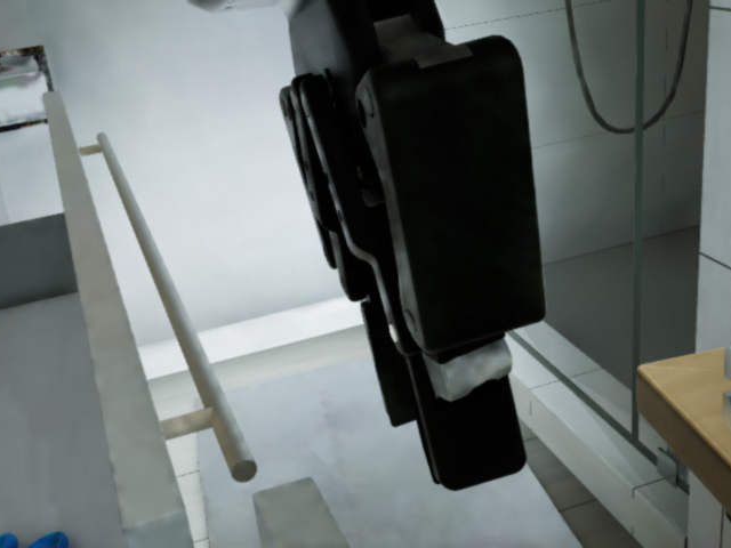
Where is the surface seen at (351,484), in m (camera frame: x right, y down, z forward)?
(-0.025, 0.364, 1.562)

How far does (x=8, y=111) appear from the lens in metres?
1.665

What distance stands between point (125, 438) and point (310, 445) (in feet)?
4.660

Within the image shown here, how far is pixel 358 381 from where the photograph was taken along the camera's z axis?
1880 millimetres

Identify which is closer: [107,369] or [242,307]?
[107,369]

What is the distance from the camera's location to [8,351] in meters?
0.808

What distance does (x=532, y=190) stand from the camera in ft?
0.561

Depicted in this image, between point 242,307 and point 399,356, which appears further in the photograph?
point 242,307

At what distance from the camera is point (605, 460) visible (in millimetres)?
1423

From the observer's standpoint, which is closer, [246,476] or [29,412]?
[246,476]

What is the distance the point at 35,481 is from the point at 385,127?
53.8 cm

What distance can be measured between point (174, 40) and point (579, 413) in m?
1.047

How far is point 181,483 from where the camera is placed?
163.0 centimetres

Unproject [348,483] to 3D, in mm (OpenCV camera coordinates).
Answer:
(-29, 363, 1566)

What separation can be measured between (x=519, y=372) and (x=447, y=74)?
1.574 m

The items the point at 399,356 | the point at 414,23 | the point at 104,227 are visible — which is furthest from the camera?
the point at 104,227

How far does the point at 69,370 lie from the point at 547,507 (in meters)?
0.928

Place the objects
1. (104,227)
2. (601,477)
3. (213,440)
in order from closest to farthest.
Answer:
(601,477)
(213,440)
(104,227)

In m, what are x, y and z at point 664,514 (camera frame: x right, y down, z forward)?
(0.423, 0.341, 1.296)

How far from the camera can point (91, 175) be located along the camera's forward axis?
71.47 inches

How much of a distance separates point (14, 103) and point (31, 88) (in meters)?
0.042

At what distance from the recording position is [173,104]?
5.979ft

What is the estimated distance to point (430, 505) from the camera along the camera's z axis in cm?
148.9
